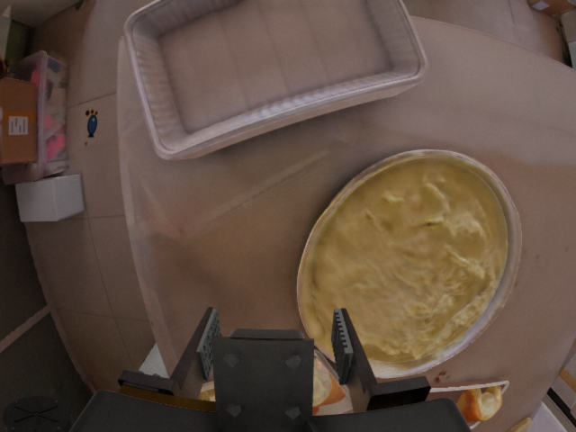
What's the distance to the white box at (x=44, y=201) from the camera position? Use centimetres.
97.3 cm.
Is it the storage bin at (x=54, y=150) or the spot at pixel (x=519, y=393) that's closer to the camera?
The spot at pixel (x=519, y=393).
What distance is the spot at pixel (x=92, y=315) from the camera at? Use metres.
1.350 m.
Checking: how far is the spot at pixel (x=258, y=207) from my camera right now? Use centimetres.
27.3 cm.
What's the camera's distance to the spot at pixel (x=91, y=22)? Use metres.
0.968 m.
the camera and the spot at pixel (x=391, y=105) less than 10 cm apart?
No.
